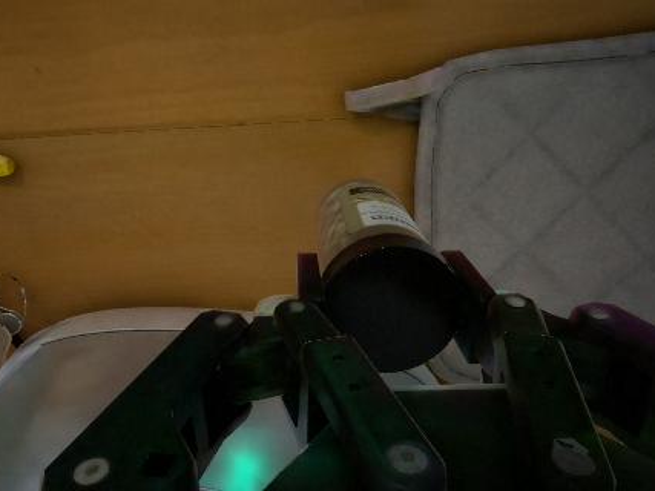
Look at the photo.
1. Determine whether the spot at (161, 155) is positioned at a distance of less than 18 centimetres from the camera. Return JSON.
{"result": false}
